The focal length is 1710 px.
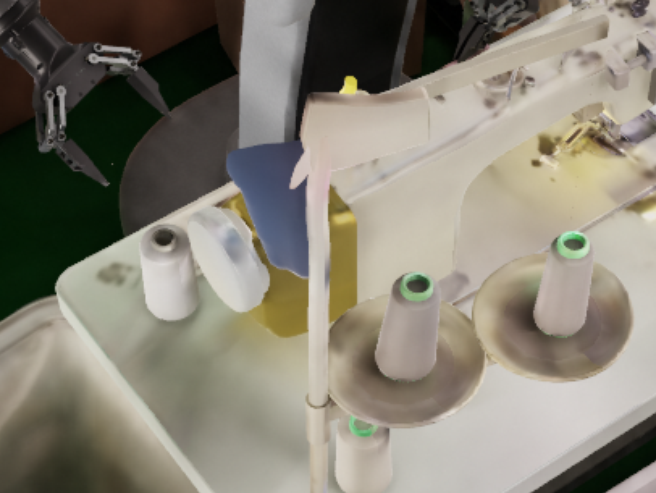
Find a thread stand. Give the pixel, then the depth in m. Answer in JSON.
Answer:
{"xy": [385, 118], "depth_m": 1.241}

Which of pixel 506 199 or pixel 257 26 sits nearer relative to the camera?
pixel 506 199

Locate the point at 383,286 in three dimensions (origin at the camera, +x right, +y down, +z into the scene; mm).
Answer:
(62, 45, 1902)

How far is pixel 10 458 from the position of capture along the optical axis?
7.400ft

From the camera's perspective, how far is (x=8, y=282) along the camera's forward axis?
2.89 m

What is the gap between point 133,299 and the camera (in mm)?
1956

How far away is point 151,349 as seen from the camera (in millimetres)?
1914

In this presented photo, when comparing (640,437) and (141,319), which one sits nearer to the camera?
(141,319)

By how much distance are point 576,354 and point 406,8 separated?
85.8cm

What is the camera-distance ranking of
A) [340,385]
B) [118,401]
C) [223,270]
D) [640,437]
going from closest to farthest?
1. [340,385]
2. [223,270]
3. [118,401]
4. [640,437]

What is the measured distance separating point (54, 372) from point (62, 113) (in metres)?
0.60

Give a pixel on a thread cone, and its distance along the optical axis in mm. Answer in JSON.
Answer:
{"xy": [403, 361], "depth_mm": 1489}

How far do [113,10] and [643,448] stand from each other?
3.919ft

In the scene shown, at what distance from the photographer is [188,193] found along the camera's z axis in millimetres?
2659

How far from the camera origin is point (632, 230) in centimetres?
200.3

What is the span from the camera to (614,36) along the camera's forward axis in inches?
74.40

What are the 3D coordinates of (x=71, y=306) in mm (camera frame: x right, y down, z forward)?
(-293, 68, 1952)

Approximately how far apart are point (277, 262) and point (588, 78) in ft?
1.98

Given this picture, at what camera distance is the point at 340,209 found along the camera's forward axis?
1.75 metres
